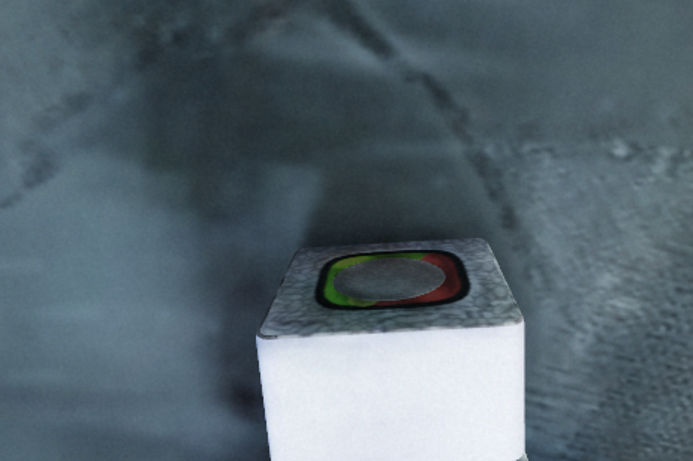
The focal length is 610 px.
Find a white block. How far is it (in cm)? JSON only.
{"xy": [443, 315], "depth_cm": 8.4}
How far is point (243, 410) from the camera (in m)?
0.126
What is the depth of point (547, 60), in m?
0.108
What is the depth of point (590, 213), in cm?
11.5
